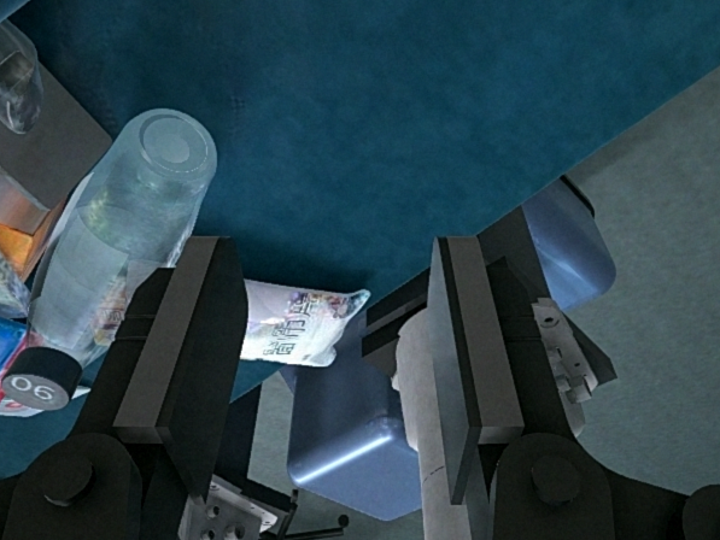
Prompt: What's the depth to the white tissue pack at (279, 311)? A rough figure will do. Answer in a sentence.
Response: The camera sees the white tissue pack at (279, 311) at a depth of 46 centimeters.

Prompt: From the spot at (381, 80), how far is the white tissue pack at (279, 311)? A rough figure will do. Answer in a sentence.
Response: The direct distance between the spot at (381, 80) and the white tissue pack at (279, 311) works out to 20 centimeters.

Prompt: Distance of the clear bottle at (127, 223) from the lens? A rough figure will do. Answer in a sentence.
Response: In camera coordinates, the clear bottle at (127, 223) has a depth of 29 centimeters.

Prompt: What's the z-distance of the spot at (381, 80) from the camera? A rough figure will do. Answer in a sentence.
Response: From the lens, the spot at (381, 80) is about 36 centimeters away.

Prompt: distance camera the spot at (76, 82)
A rough figure will do. Answer in a sentence.
Response: The spot at (76, 82) lies at roughly 37 centimeters from the camera.

Prompt: Between the spot at (226, 282) and the spot at (501, 180), how much farther out is the latter? A rough figure will do. Answer in a sentence.
Response: Relative to the spot at (226, 282), the spot at (501, 180) is further back by 33 centimeters.

Prompt: Please tell me the depth of the spot at (542, 11) as seen from the camera. A rough figure will do. Answer in a sentence.
Response: The range from the camera to the spot at (542, 11) is 33 centimeters.

Prompt: distance the clear bottle at (127, 223) and the spot at (341, 24)
A rough figure will do. Answer in a sentence.
Response: distance from the clear bottle at (127, 223) to the spot at (341, 24) is roughly 18 centimeters

